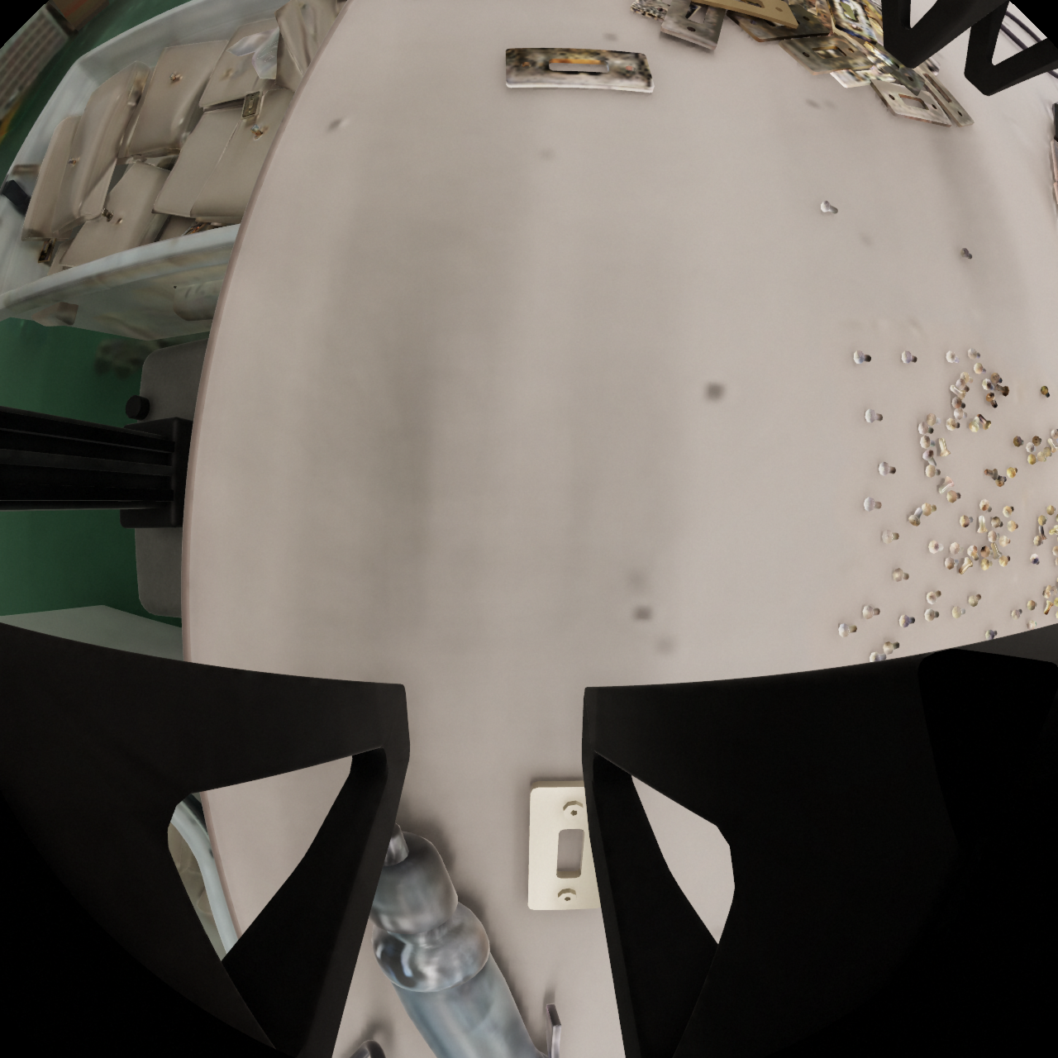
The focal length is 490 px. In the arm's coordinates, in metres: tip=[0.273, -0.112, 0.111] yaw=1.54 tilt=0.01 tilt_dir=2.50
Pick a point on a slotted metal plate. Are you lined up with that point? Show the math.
Slotted metal plate: pixel (886, 99)
Going straight down, the gripper lands at: (502, 665)
Gap right in the image ≈ 0.150 m
Gap up in the image ≈ 0.206 m
Image right, in the arm's axes = (cos(yaw), sin(yaw)) = (cos(1.54), sin(1.54)) = (0.031, 1.000)
Image up, in the arm's axes = (-sin(yaw), cos(yaw)) = (-1.000, 0.031)
Move = gap right · image right + gap up · image up = 0.150 · (0.031, 1.000) + 0.206 · (-1.000, 0.031) = (-0.201, 0.156) m
Goal = tip + move = (0.273, -0.112) + (-0.201, 0.156) = (0.072, 0.044) m
Length of the move = √((-0.201)² + 0.156²) = 0.254 m
Lined up (within 0.02 m)? 0.254 ≥ 0.02, so no
